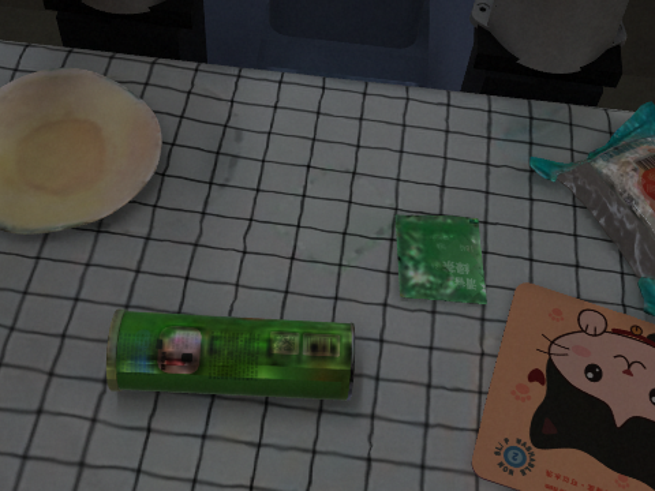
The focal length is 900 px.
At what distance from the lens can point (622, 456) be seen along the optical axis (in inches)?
31.39

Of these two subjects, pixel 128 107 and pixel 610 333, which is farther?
pixel 128 107

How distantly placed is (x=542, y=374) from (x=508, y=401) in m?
0.045

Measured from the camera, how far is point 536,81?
104.4 centimetres

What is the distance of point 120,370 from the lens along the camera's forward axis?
0.754m

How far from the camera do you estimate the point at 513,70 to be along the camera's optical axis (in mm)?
1042

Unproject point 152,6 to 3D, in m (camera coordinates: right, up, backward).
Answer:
(-0.199, 0.272, -1.030)

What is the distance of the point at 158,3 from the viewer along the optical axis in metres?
1.032

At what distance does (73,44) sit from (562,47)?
572mm

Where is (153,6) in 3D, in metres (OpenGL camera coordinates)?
(-0.197, 0.272, -1.030)

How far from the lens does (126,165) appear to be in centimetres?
92.1

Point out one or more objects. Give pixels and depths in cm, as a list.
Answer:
- green chip can [257,360]: 75.6 cm
- cream bowl [22,177]: 91.2 cm
- green sachet [440,253]: 89.7 cm

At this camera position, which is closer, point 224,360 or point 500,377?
point 224,360

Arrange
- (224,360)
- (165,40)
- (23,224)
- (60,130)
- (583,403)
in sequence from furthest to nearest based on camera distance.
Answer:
(165,40)
(60,130)
(23,224)
(583,403)
(224,360)

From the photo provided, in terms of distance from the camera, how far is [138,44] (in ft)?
3.497

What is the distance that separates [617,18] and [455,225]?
323mm

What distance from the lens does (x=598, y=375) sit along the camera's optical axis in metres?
0.838

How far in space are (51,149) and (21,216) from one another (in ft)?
0.287
